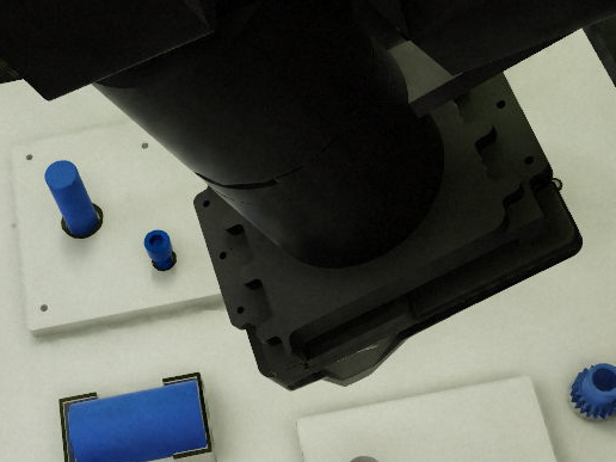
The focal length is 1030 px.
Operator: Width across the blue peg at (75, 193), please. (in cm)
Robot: 1.5 centimetres.
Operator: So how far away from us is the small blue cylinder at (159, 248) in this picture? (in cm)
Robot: 48.7 centimetres.
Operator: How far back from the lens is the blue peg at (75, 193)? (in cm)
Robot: 48.7 centimetres.
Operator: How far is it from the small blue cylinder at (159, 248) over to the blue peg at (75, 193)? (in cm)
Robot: 4.7 centimetres.
